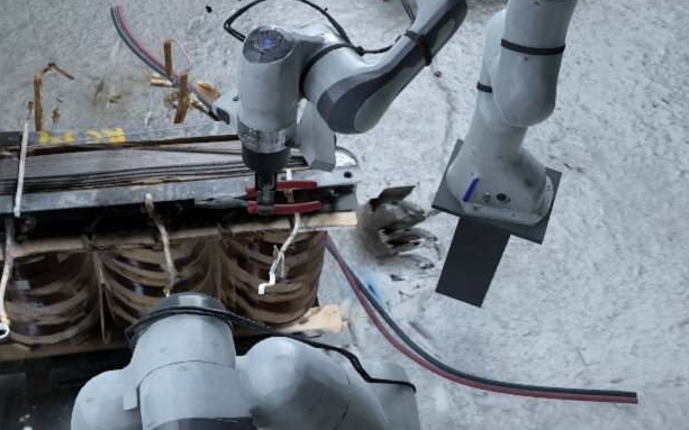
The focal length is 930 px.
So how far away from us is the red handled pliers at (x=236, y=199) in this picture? 5.0 ft
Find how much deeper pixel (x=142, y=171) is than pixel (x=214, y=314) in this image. 2.0 ft
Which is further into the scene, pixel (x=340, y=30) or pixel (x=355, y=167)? Pixel (x=355, y=167)
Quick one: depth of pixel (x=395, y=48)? 4.2 ft
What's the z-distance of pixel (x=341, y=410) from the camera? 3.4 ft
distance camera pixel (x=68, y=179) 5.3 ft
